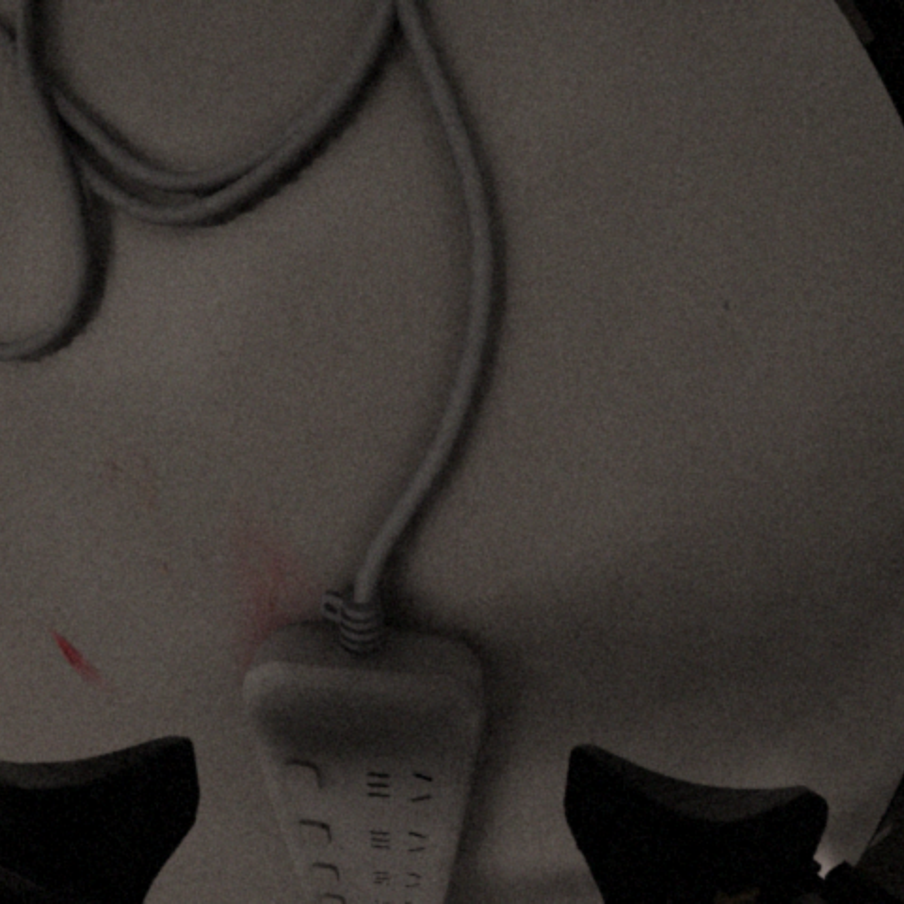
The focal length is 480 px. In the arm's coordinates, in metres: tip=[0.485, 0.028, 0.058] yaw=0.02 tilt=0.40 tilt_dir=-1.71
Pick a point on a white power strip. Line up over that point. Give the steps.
White power strip: at (356, 699)
Spot straight below the gripper: (385, 735)
Offset right in the image ≈ -0.007 m
Offset up in the image ≈ 0.015 m
Image right, in the arm's axes = (cos(yaw), sin(yaw)) = (cos(0.02), sin(0.02)) = (1.000, 0.020)
Image up, in the arm's axes = (-sin(yaw), cos(yaw)) = (-0.020, 1.000)
Move = offset right × image right + offset up × image up = -0.007 × (1.000, 0.020) + 0.015 × (-0.020, 1.000) = (-0.007, 0.015) m
Goal = tip + move = (0.485, 0.028) + (-0.007, 0.015) = (0.478, 0.043) m
Distance to move = √((-0.007)² + 0.015²) = 0.017 m
Lined up to begin with (within 0.02 m)? 0.017 < 0.02, so yes
